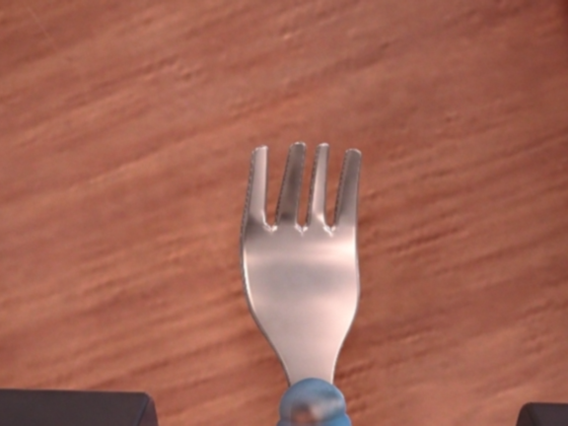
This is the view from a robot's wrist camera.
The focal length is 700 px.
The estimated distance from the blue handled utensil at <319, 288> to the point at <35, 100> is 4.1 inches.
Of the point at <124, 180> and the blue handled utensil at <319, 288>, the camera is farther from the point at <124, 180>.
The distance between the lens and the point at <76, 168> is 7.9 inches.
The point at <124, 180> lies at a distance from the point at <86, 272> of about 1.1 inches.
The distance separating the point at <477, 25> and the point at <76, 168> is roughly 4.8 inches.
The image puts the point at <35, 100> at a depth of 7.9 inches.
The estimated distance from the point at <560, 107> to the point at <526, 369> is 2.9 inches.
